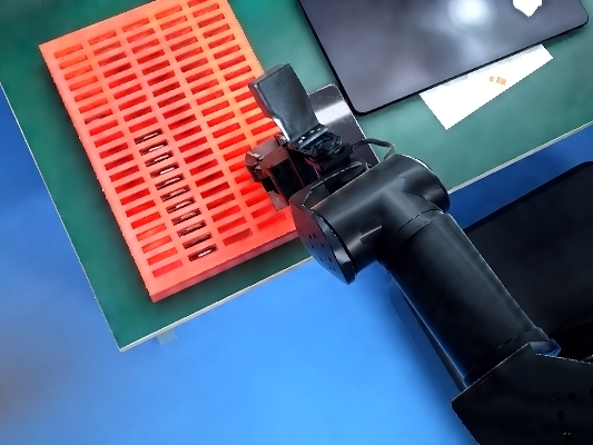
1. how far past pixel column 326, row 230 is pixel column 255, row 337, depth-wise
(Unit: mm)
approximately 1110 mm
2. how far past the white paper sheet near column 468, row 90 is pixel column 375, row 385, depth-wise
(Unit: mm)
approximately 666 mm
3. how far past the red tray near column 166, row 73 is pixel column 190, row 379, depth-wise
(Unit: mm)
approximately 714 mm
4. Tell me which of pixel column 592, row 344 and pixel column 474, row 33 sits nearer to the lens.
pixel column 474, row 33
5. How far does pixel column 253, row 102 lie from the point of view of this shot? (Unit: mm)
approximately 1035 mm
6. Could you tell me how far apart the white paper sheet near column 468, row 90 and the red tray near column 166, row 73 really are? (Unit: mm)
approximately 431 mm
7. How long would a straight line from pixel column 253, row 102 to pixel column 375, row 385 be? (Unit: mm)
approximately 954 mm
